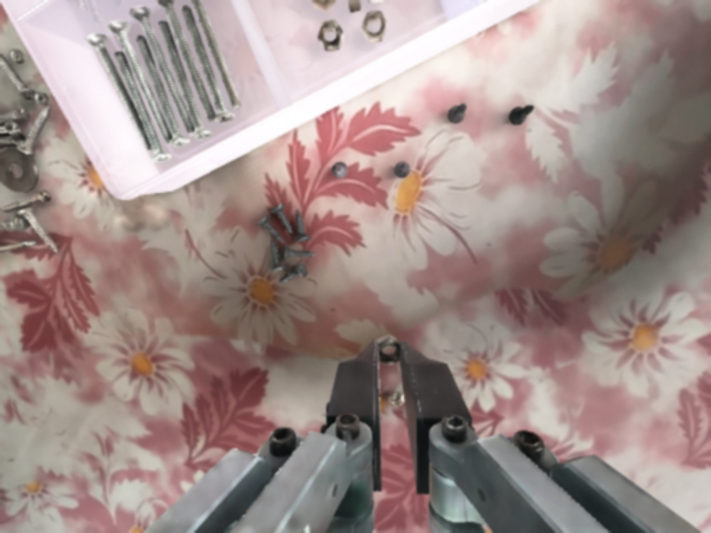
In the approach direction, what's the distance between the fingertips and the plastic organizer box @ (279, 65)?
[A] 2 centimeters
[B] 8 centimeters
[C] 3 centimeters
C
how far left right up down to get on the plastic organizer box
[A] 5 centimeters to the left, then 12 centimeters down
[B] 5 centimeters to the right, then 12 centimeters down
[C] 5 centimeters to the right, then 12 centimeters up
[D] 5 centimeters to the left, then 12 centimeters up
D
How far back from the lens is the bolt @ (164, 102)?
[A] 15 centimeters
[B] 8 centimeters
A
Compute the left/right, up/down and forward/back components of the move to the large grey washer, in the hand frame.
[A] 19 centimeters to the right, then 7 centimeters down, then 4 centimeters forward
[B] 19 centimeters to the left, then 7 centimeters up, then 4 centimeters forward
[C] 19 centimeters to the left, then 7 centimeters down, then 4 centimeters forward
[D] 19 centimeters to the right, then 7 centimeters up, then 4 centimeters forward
B
